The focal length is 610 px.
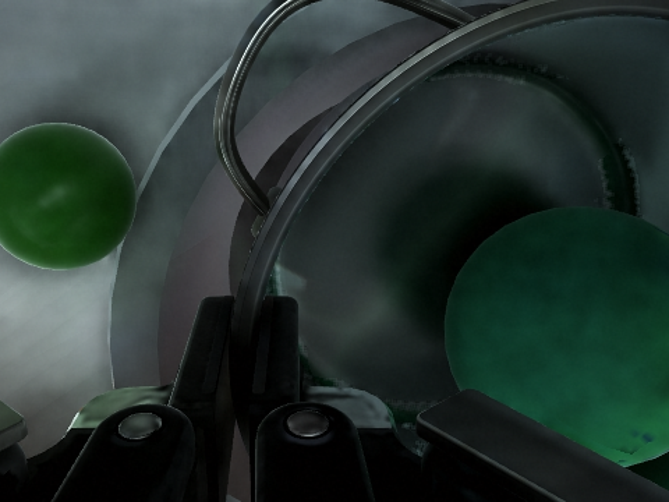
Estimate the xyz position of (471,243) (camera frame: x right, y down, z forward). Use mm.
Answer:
(36, -2, 162)

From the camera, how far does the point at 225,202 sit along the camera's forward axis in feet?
0.51

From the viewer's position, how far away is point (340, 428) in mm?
69

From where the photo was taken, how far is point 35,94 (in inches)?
4.47

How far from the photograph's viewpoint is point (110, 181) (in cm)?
10.6

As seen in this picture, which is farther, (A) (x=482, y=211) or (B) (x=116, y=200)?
(A) (x=482, y=211)

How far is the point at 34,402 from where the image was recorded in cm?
13.3

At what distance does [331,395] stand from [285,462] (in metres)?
0.02

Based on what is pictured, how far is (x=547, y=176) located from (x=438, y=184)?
3.0 cm

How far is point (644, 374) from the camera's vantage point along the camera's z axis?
11.3cm

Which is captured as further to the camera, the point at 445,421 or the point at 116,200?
the point at 116,200

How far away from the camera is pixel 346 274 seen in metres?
0.16

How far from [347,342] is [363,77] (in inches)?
2.75

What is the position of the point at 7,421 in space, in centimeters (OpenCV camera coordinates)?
(-3.5, 1.8, 6.3)

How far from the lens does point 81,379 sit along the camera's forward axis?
0.438 ft

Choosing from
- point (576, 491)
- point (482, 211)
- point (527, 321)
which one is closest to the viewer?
point (576, 491)

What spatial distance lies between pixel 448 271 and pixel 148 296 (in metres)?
0.08
